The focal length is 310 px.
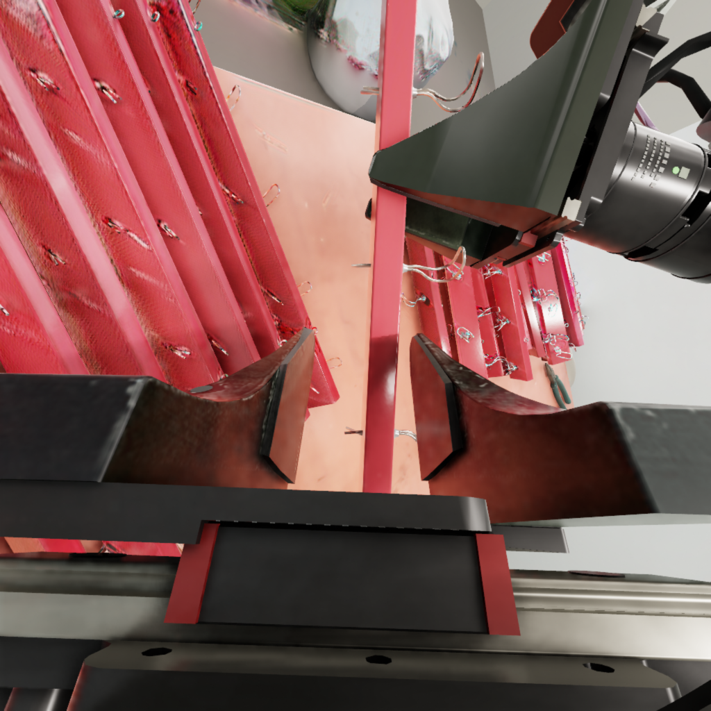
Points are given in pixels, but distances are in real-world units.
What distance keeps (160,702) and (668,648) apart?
0.047 meters

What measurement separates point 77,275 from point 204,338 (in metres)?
0.079

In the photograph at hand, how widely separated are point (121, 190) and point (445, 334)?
378 mm

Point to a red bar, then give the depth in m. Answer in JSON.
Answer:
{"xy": [373, 450], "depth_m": 0.158}

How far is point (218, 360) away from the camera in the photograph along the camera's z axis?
242mm

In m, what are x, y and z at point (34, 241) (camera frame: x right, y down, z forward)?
(-0.198, -0.070, 0.194)

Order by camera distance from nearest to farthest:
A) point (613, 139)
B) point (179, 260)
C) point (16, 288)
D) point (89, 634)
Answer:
point (89, 634)
point (613, 139)
point (16, 288)
point (179, 260)

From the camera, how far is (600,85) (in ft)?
0.413

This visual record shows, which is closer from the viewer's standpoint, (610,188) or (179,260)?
(610,188)

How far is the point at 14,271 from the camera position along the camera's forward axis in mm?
169

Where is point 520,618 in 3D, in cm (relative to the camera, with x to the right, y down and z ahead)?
(1.7, 2.7, 3.2)

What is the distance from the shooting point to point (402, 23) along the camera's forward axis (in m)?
0.147

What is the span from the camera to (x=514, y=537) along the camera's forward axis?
0.074 meters

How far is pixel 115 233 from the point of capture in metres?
0.211

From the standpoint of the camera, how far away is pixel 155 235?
216mm

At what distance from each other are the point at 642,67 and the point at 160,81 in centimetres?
29.6

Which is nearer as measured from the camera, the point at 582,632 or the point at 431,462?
the point at 582,632

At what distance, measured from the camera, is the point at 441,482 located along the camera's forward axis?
0.353 ft
